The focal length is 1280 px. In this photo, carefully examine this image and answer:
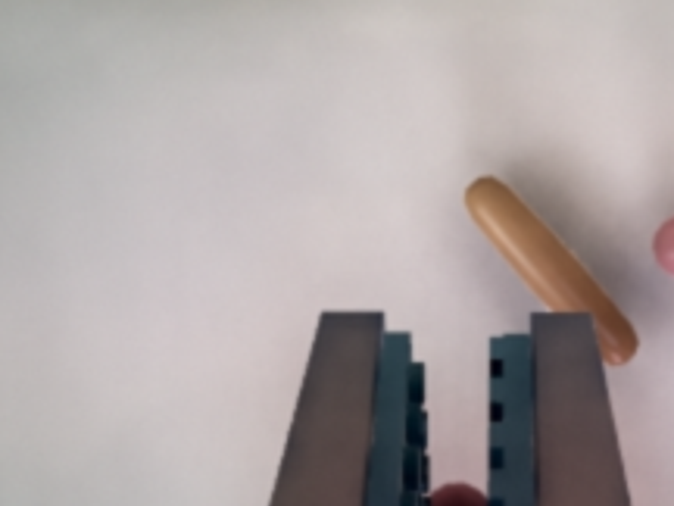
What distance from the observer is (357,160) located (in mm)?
131

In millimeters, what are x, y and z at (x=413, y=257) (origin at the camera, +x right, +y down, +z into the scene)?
(8, 0, 130)

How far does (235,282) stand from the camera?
13.2 centimetres

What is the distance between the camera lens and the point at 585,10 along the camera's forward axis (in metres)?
0.128

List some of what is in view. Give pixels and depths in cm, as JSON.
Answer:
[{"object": "brown cylinder", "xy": [575, 285], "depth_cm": 12.2}]

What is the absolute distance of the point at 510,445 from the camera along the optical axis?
86 mm

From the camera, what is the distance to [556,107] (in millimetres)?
128

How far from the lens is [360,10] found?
0.428ft

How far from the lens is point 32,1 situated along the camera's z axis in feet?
0.442

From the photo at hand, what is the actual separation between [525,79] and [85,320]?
51 millimetres

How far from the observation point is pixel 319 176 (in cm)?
13.1

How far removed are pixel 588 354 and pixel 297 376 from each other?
4.7 cm

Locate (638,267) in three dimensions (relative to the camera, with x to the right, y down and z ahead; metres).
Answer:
(0.031, 0.001, 0.127)
